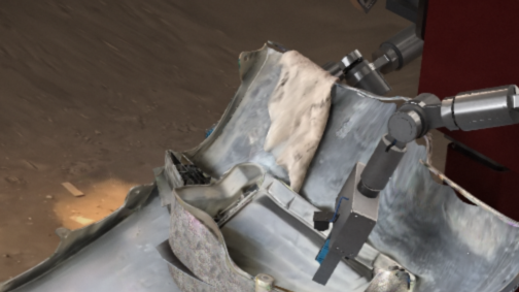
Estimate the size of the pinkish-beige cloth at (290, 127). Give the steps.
Actual size ≈ 18.8 cm
Edges: (279, 166), (311, 61)
Apparent size = sqrt((311 - 279)^2 + (166 - 61)^2) = 110 px
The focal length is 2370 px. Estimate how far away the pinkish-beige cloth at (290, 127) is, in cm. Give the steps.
Depth = focal length * actual size / apparent size = 2370 * 18.8 / 110 = 405.1 cm
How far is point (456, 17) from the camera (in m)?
3.977
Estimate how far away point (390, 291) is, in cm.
383.1
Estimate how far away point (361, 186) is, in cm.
371.0
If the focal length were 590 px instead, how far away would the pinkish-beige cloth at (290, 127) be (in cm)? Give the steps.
Depth = focal length * actual size / apparent size = 590 * 18.8 / 110 = 100.8 cm
